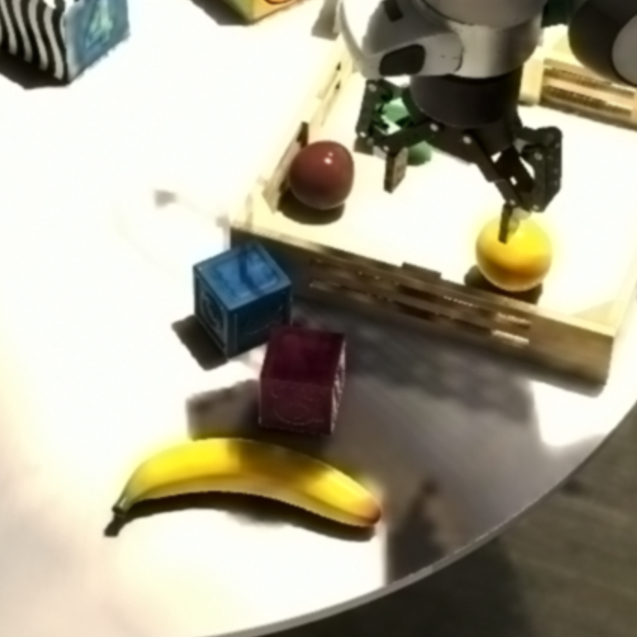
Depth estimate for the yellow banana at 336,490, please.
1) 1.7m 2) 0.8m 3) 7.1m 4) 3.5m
1

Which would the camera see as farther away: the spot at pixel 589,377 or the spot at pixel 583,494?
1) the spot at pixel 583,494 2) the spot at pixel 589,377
1

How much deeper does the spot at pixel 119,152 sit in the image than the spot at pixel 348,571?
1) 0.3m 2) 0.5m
1

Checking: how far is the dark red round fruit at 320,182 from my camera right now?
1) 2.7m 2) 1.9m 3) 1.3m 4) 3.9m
2

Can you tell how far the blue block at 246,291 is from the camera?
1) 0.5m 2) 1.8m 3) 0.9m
2

